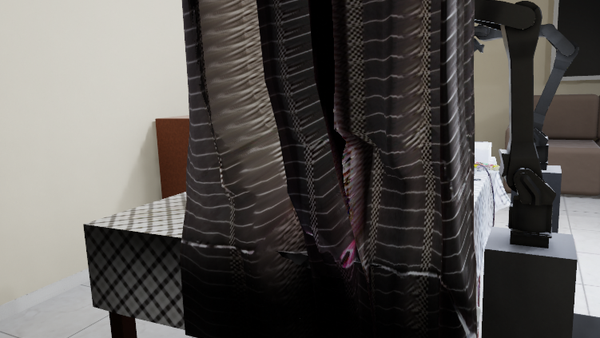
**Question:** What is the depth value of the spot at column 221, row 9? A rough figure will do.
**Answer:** 33 inches.

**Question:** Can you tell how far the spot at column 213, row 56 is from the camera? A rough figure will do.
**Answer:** 33 inches.

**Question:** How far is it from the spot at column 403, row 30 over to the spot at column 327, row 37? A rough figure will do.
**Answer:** 5 inches.

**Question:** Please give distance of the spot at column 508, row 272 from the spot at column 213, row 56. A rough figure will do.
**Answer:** 25 inches.

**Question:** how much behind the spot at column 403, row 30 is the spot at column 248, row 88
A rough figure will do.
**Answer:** 7 inches.

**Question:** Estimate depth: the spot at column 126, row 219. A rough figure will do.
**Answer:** 43 inches.

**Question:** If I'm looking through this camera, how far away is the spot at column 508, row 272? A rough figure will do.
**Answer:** 32 inches.

